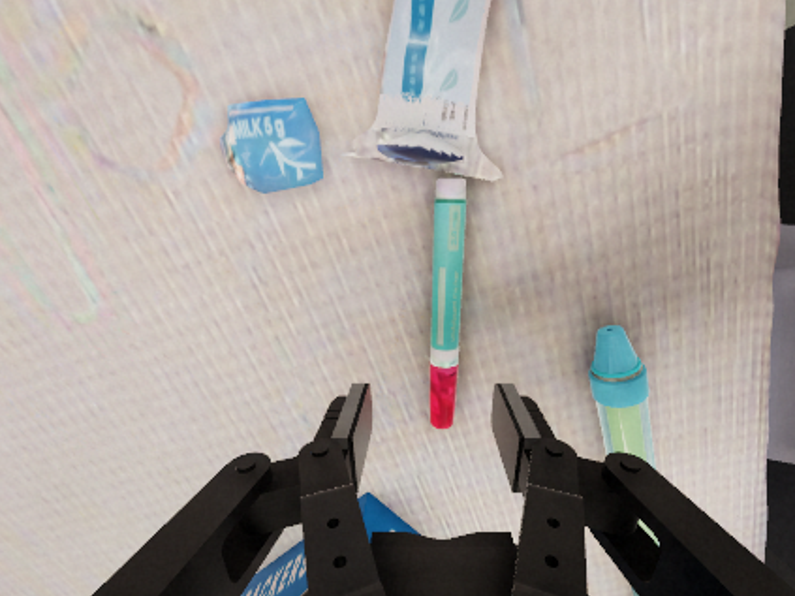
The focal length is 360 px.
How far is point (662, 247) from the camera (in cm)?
20.7
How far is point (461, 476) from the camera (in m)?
0.271
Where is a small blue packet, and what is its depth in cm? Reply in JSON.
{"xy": [265, 164], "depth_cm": 18.1}
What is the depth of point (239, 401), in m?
0.245
